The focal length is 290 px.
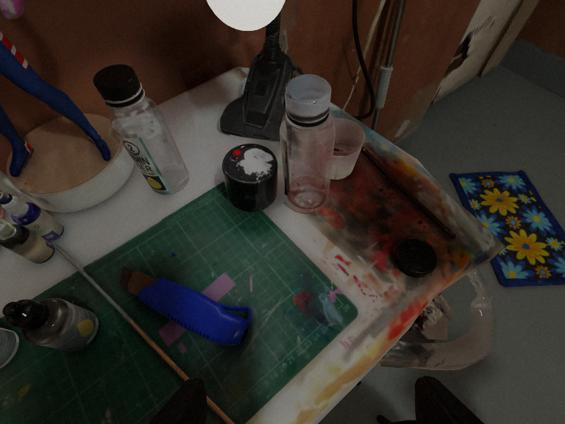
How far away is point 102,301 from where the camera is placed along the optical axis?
0.293m

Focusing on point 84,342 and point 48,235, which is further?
point 48,235

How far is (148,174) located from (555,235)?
1.418 m

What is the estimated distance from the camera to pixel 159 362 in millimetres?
263

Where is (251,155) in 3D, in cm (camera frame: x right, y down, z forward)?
(-3.6, -6.3, 32.6)

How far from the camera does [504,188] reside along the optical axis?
1235 millimetres

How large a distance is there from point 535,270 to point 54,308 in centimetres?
135.1

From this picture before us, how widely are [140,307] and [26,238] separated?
132mm

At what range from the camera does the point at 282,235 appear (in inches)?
12.99

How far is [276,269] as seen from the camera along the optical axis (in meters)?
0.309

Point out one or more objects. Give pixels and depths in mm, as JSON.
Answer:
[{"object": "blue flowered mat", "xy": [515, 207], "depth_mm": 1187}, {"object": "clear tall bottle", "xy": [137, 135], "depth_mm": 278}, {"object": "black jar lid", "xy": [410, 260], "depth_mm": 302}]

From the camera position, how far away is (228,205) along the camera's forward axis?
0.352 metres

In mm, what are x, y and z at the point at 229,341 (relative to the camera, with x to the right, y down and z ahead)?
(-48, 114, 259)

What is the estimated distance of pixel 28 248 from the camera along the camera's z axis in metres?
0.292

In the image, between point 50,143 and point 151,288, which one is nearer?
point 151,288

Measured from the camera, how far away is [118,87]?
9.58 inches

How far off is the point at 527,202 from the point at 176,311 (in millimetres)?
1425
